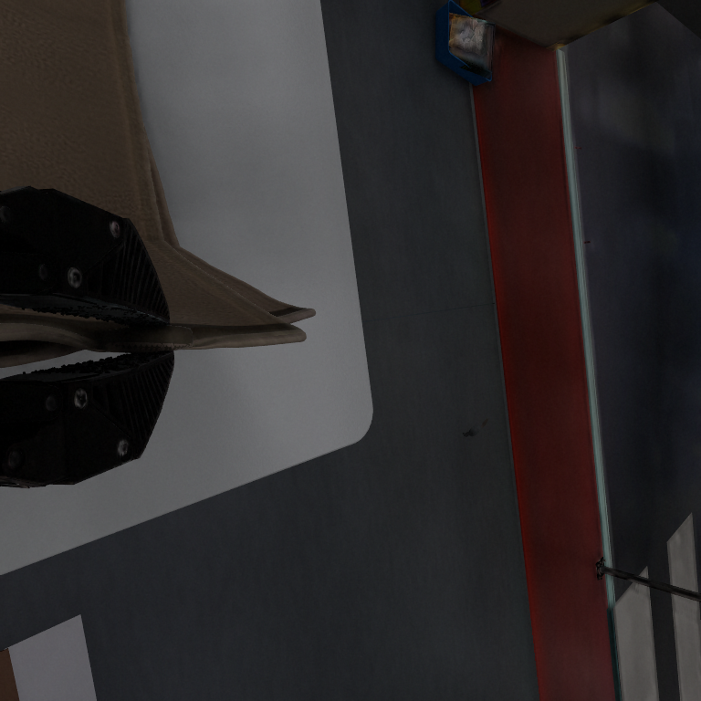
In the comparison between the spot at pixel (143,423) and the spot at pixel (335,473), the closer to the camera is the spot at pixel (143,423).
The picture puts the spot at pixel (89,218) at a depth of 5.3 inches.
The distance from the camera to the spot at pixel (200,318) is 9.6 inches.
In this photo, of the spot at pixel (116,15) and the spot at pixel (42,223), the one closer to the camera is the spot at pixel (42,223).
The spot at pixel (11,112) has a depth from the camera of 14.0 inches.
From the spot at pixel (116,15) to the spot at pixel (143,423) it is 17.0 inches.
